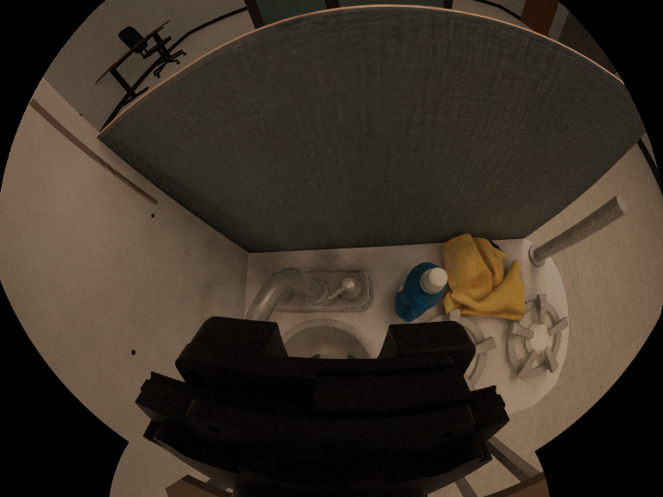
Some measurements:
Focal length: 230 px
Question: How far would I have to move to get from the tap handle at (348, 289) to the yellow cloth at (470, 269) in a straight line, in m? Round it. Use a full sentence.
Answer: The yellow cloth at (470, 269) lies at a distance from the tap handle at (348, 289) of about 0.17 m.

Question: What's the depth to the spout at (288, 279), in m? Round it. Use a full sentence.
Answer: In this image, the depth of the spout at (288, 279) is roughly 0.19 m.

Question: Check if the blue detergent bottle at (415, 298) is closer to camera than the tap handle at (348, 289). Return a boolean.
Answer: True

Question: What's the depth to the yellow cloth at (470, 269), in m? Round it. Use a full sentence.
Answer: From where the picture was taken, the yellow cloth at (470, 269) is about 0.28 m away.

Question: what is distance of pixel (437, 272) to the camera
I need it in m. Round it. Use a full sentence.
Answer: From the viewpoint of this photo, pixel (437, 272) is 0.20 m away.

